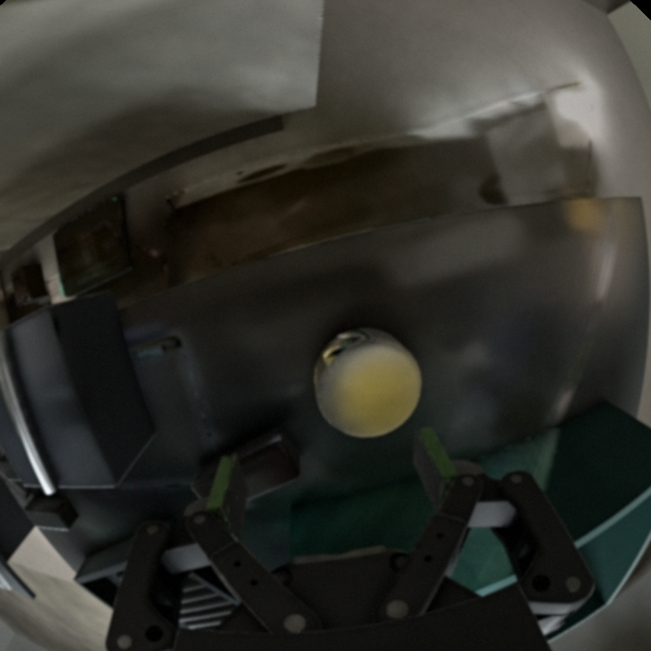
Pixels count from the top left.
Which has the larger depth value, the silver metal rod at (21, 408) or pixel (81, 259)? Reply in plain English. Answer: Pixel (81, 259).
How far away from the viewer does the pale yellow disc at (353, 383) sit, in inches? Reply in plain English. Answer: Looks like 7.4 in.
What depth would a depth sensor at the camera report for pixel (308, 347), in inches? Reply in plain English. Answer: About 8.3 in.
I want to know how far the dark grey box at (74, 429) is from the camera. Measure in inches. Reply in plain English. Answer: Approximately 5.5 in.
